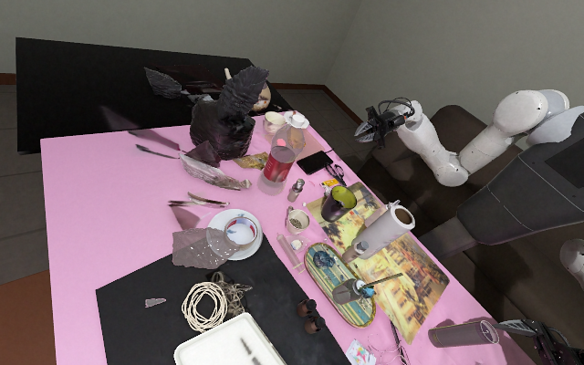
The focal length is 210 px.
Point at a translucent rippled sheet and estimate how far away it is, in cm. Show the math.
Location: (191, 247)
Edges: (173, 248), (239, 248)
Size in pixels = 239 − 173 = 66 px
Real size ≈ 15.2 cm
Depth = focal length × real size / size in pixels = 210 × 15.2 / 66 = 48.4 cm
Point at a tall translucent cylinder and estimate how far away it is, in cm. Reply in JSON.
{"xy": [440, 338], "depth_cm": 53.6}
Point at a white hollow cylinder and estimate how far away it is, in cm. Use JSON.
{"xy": [399, 224], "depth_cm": 51.3}
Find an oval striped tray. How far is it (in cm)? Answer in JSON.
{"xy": [317, 274], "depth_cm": 56.8}
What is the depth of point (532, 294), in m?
1.254
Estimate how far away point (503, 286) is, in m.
1.334
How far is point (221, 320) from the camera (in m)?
0.430
